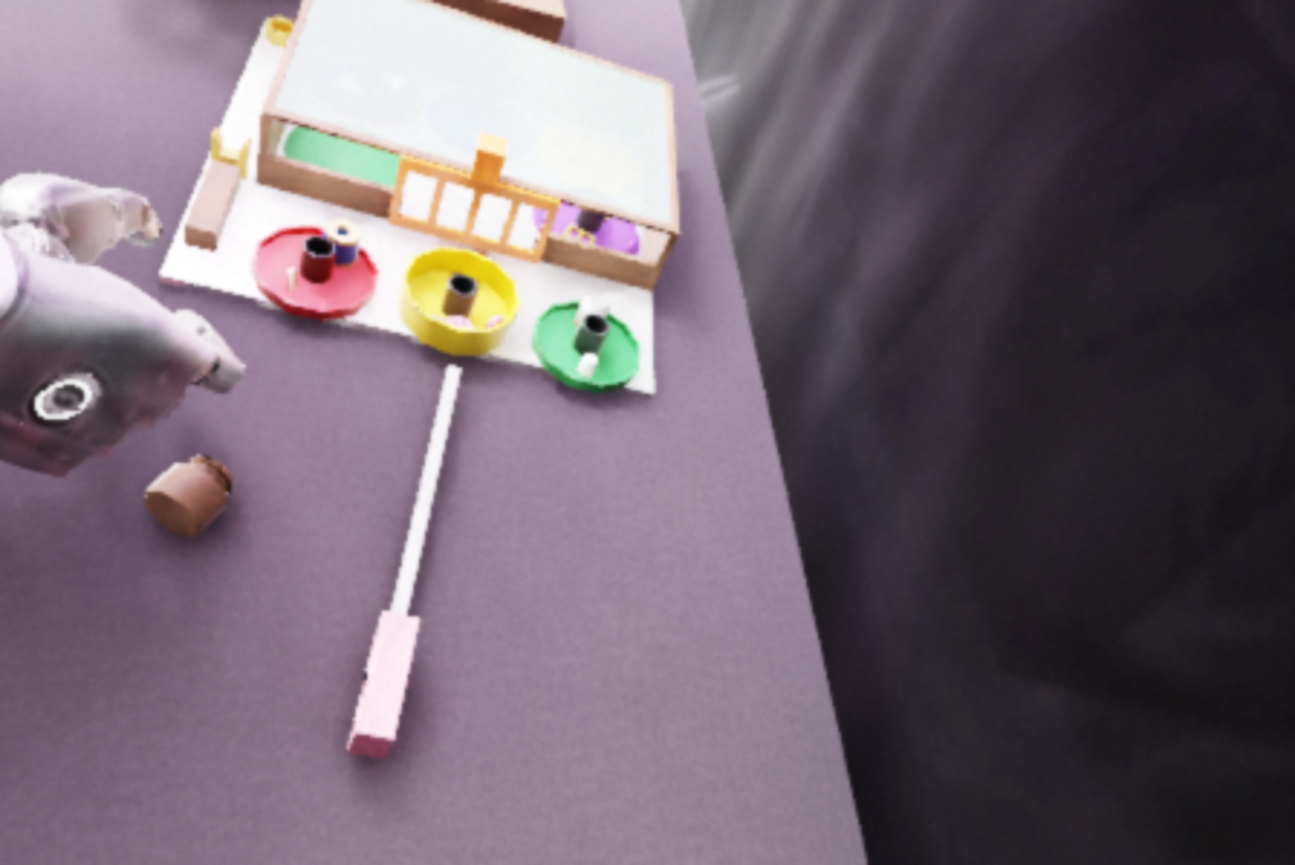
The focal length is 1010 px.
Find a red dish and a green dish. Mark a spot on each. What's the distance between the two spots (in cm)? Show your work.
Red dish: at (319, 293), depth ≈ 62.6 cm
Green dish: at (570, 354), depth ≈ 67.4 cm
Difference across the image ≈ 15.4 cm
Depth difference = 67.4 - 62.6 = 4.8 cm
Distance = √(difference across the image² + depth difference²) = √(15.4² + 4.8²) = 16.1 cm
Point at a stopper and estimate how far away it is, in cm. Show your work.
Position in the image: (183, 484)
Opposite edges: (161, 523), (222, 463)
Apparent span = √((222 - 161)² + (523 - 463)²) = 86 px
Actual span ≈ 4.1 cm
Distance = focal length × actual span / apparent span = 1010 × 4.1 / 86 = 48.2 cm
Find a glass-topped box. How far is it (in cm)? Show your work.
Position in the image: (319, 125)
Opposite edges: (223, 119), (678, 228)
Apparent span = √((678 - 223)² + (228 - 119)²) = 468 px
Actual span ≈ 32.0 cm
Distance = focal length × actual span / apparent span = 1010 × 32.0 / 468 = 69.1 cm
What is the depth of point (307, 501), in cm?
54.9
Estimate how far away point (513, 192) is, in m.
0.67
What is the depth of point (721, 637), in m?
0.59
